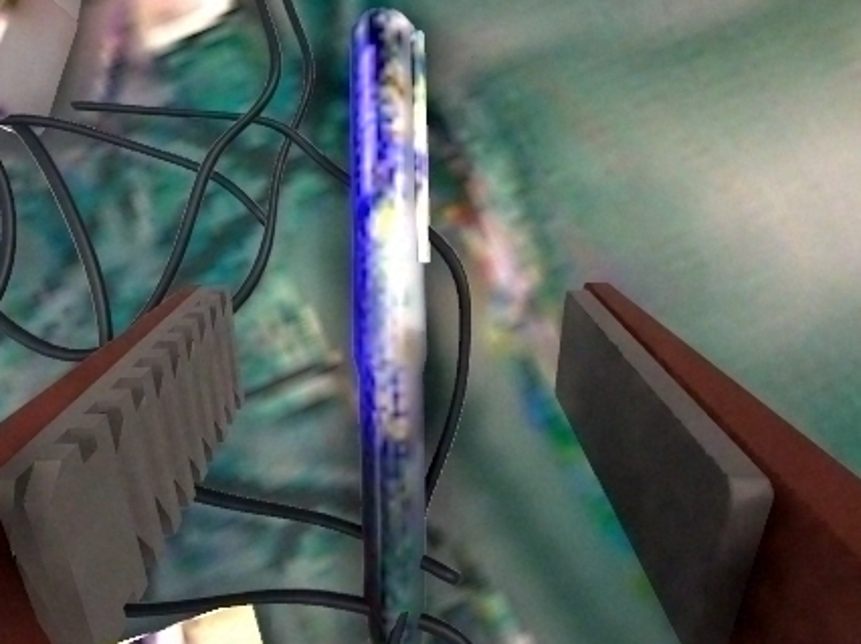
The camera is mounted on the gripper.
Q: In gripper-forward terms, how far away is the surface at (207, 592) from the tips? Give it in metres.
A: 0.010
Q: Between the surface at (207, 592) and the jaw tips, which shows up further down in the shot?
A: The surface at (207, 592)
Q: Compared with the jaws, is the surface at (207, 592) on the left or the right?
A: left
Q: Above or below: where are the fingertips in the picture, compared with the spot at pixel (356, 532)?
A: Above
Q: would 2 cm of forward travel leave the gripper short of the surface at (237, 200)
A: Yes
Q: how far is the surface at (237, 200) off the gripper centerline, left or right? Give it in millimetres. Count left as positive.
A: +38
